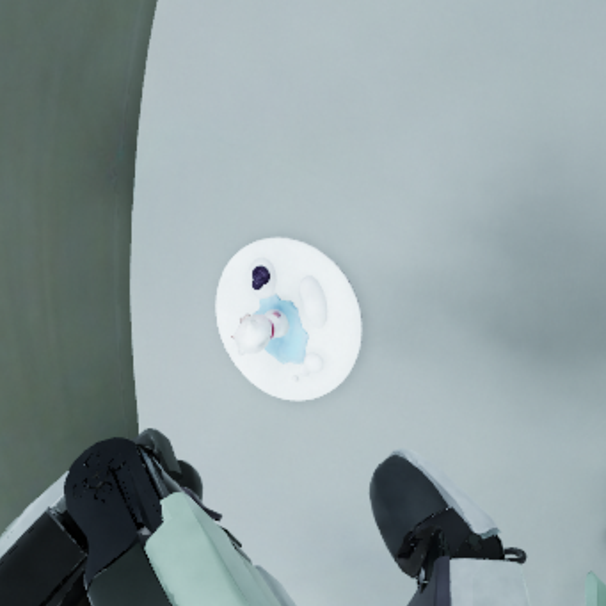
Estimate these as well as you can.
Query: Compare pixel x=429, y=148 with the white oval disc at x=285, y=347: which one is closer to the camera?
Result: pixel x=429, y=148
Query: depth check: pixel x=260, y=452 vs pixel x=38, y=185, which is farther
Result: pixel x=38, y=185
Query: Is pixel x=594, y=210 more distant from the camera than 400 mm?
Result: No.
